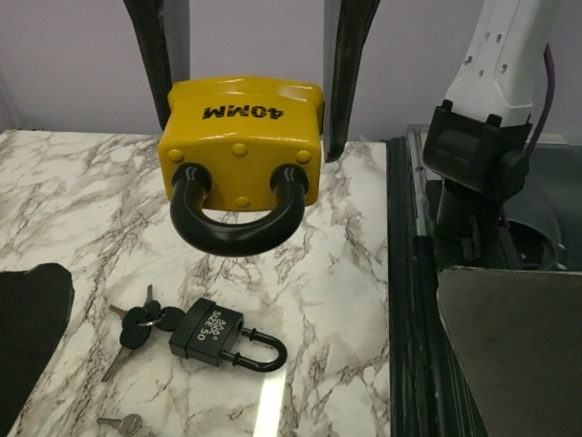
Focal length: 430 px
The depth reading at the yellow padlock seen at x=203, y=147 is 4.4 inches.
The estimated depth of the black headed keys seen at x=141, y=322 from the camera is 16.0 inches.
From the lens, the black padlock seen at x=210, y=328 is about 15.3 inches away.
